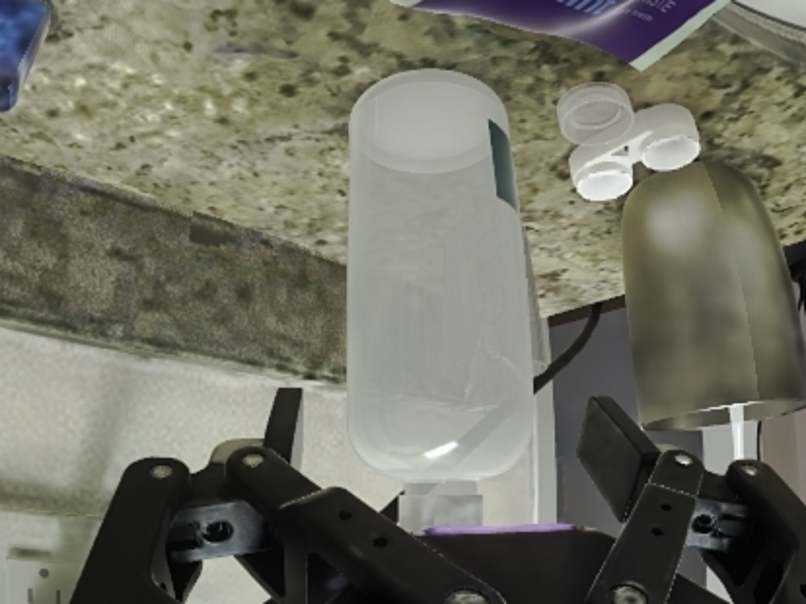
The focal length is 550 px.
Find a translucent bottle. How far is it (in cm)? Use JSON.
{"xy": [429, 328], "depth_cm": 14.6}
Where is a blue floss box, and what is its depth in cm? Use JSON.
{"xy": [2, 34], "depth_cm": 12.0}
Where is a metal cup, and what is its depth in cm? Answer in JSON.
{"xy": [721, 273], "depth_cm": 18.1}
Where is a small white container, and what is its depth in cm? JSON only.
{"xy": [653, 139], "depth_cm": 17.5}
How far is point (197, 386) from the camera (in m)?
0.27
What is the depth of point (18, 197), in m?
0.21
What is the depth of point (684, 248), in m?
0.19
